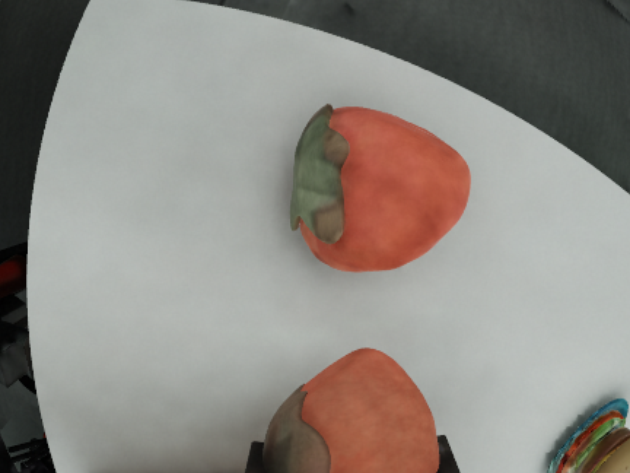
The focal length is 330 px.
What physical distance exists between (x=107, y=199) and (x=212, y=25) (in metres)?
0.09

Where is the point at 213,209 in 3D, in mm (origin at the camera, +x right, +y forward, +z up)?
(-42, 132, 11)

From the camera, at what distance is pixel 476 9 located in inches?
31.40

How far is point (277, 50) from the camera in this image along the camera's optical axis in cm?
12.0

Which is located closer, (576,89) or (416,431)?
(416,431)

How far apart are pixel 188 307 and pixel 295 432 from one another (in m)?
0.09

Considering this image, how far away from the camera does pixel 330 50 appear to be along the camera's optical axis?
12.1cm

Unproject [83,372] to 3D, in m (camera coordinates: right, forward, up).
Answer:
(-0.132, 0.146, -0.078)

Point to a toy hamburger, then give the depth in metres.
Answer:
[601,472], 0.132 metres

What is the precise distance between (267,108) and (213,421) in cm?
15.7

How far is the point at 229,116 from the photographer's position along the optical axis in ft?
0.41

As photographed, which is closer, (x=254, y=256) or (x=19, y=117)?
(x=254, y=256)

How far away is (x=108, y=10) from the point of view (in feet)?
0.36

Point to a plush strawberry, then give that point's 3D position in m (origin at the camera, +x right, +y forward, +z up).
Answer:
(417, 183), at (0.024, 0.075, 0.012)

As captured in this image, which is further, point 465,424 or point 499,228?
point 465,424

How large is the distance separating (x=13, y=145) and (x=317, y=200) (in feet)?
4.34

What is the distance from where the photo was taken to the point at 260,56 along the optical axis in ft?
0.40

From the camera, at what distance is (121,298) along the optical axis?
138 mm

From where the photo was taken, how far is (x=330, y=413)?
7.2cm
